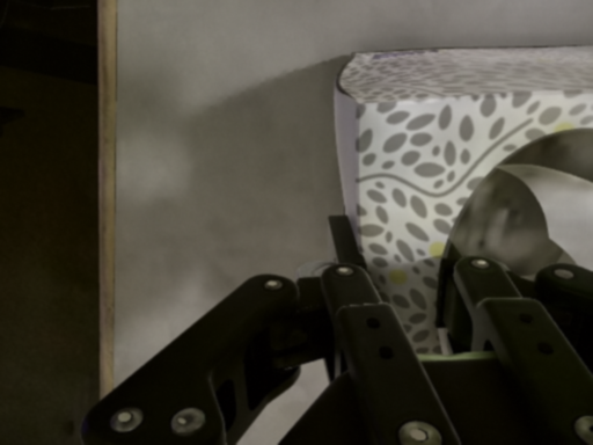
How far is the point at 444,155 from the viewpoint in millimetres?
125

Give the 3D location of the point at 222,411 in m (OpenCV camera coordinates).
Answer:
(-0.016, 0.041, 0.106)

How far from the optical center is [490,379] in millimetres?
90

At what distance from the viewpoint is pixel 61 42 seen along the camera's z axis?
0.89m

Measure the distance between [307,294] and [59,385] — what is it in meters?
1.49

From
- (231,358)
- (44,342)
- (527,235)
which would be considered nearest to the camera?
(231,358)

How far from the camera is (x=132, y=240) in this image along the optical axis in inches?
11.89

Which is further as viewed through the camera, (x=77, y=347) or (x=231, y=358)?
(x=77, y=347)

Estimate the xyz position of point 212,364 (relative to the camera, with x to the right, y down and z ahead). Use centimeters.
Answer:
(-1.6, 2.7, 9.4)

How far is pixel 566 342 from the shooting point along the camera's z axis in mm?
89

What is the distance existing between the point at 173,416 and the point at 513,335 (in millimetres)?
62

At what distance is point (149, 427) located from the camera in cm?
7.9

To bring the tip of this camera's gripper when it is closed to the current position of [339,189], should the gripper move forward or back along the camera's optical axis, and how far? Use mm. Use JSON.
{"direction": "forward", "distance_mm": 110}

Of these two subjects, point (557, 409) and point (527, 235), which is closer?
point (557, 409)

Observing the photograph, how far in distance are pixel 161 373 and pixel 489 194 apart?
0.15m

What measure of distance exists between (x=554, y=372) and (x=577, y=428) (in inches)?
0.48

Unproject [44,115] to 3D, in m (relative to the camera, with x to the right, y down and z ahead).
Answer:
(-0.540, -0.230, 1.051)

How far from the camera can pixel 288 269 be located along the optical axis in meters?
0.30

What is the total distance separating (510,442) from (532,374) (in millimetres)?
12

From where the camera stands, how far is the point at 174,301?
32.0 cm

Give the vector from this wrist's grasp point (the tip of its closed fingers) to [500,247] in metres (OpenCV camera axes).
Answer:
(0.056, 0.004, 0.034)

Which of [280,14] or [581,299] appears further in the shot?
[280,14]

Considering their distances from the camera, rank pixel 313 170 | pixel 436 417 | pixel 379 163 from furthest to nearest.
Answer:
pixel 313 170, pixel 379 163, pixel 436 417

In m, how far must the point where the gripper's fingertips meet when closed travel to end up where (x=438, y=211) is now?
0.04

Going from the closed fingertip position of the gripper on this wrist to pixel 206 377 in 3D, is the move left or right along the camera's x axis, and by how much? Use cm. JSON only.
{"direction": "left", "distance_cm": 4.5}

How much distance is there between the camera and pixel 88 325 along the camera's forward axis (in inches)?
50.54

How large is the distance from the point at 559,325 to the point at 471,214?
0.09 meters
